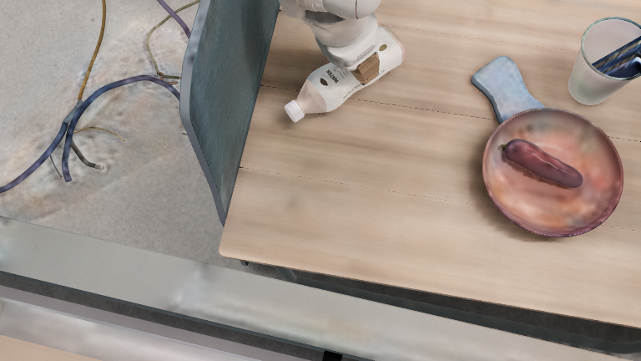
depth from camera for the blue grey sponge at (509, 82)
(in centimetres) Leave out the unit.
103.7
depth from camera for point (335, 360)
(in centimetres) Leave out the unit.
103.7
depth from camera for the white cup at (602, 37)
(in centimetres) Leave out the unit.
98.0
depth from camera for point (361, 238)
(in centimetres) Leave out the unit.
98.7
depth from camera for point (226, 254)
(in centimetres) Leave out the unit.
99.1
